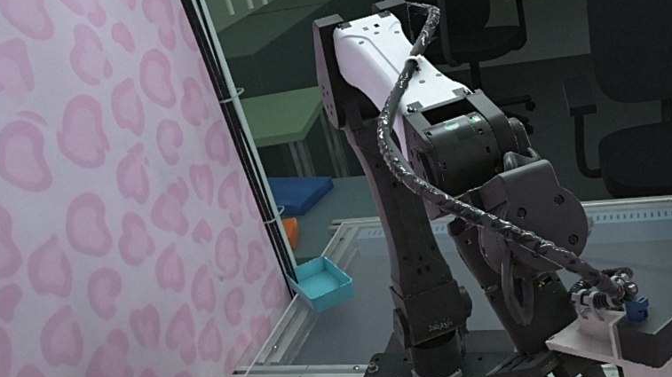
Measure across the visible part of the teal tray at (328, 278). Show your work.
Actual span ~ 8.6 cm
Opposite edges: (297, 294), (344, 272)
Span in the image = sqrt((344 - 297)**2 + (294 - 272)**2) = 52 px
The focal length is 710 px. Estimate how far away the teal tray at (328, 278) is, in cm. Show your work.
Distance = focal length * actual span / span in the image = 710 * 8.6 / 52 = 117.4 cm
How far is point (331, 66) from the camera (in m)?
0.685
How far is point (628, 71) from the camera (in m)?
2.150
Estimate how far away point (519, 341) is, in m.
0.531
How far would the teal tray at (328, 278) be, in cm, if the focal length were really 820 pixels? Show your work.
Distance = focal length * actual span / span in the image = 820 * 8.6 / 52 = 135.6 cm
